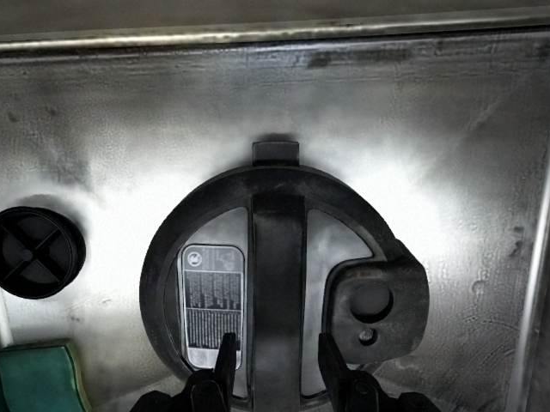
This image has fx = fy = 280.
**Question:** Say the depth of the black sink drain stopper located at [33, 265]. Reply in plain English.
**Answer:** I'd estimate 24.1 centimeters.

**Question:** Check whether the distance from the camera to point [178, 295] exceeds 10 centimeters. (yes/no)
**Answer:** Yes

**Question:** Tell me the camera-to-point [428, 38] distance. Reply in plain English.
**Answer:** Estimated at 22.8 centimeters.

